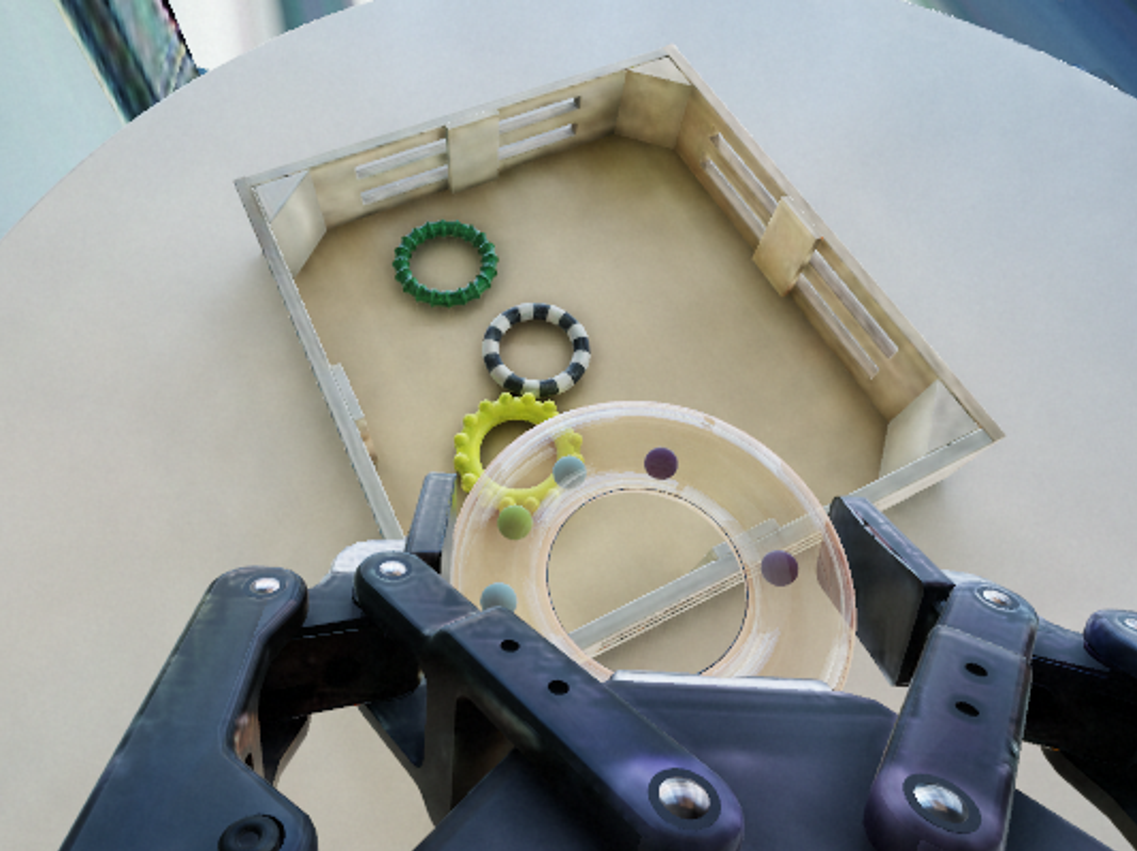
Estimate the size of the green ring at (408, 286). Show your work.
Physical size ≈ 6.0 cm
Opposite edges: (395, 257), (496, 269)
Size in pixels = √((496 − 395)² + (269 − 257)²) = 102 px
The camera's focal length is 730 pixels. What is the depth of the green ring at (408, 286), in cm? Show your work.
Distance from the camera = focal length × physical size / size in pixels = 730 × 6.0 / 102 = 42.9 cm
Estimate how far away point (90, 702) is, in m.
0.33
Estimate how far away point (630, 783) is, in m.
0.07
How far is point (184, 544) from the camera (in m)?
0.36
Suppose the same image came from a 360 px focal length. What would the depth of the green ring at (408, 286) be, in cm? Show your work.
Distance from the camera = focal length × physical size / size in pixels = 360 × 6.0 / 102 = 21.2 cm
